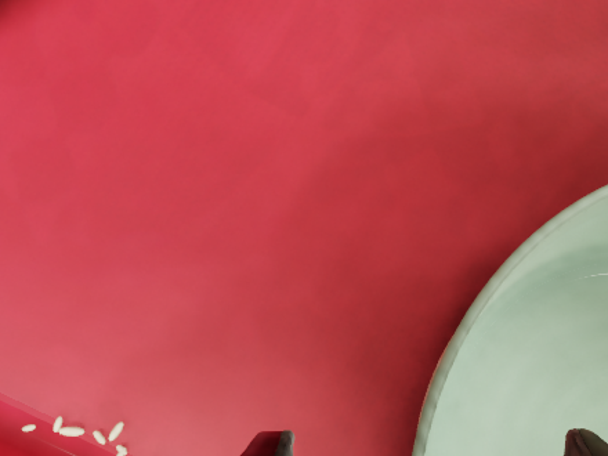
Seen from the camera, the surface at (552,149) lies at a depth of 17.3 centimeters.
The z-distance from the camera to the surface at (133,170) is 16.6 centimeters.
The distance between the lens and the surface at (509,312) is 16.5 centimeters.
